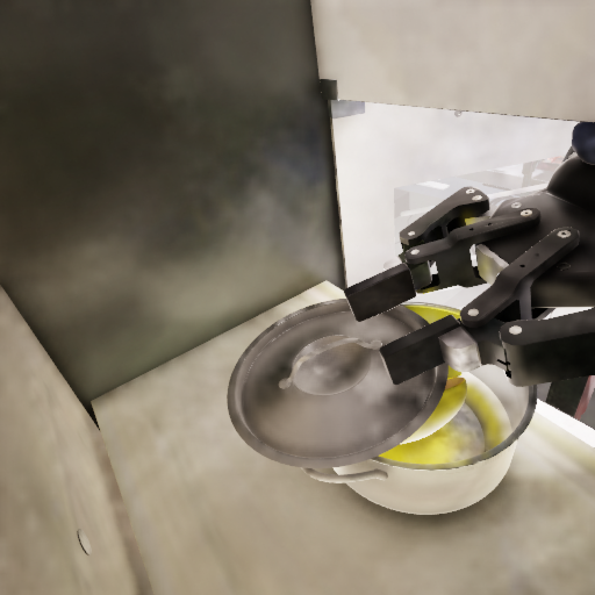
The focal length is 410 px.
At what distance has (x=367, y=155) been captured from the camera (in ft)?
1.140

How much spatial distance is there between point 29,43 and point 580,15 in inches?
10.27

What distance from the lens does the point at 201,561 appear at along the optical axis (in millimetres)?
212

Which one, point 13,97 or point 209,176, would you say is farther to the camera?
point 209,176

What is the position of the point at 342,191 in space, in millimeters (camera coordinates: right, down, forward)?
(39, -93, 361)

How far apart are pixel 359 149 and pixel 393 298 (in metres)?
0.168

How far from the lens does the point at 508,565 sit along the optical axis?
19.1cm

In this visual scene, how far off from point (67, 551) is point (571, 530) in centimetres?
22.1

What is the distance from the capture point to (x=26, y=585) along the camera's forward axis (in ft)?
0.346

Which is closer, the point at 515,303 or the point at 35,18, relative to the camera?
the point at 515,303

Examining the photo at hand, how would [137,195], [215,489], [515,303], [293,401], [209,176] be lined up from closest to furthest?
[515,303] → [293,401] → [215,489] → [137,195] → [209,176]

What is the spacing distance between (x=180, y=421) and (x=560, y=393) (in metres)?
0.872

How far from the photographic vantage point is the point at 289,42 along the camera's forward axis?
29.2 cm

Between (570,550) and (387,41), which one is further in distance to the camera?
(387,41)

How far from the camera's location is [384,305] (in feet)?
0.763

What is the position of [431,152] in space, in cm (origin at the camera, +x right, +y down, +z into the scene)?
(11.6, -12.5, 35.5)

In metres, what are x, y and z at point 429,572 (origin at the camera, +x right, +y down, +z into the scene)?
(0.062, 0.129, 0.194)

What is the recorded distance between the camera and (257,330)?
36.0cm

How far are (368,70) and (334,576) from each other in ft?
0.970

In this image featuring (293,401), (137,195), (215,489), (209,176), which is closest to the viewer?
(293,401)

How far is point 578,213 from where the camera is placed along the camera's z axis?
0.665ft

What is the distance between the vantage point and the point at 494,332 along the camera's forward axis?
0.569 feet

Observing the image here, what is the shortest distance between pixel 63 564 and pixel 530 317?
20.9 cm
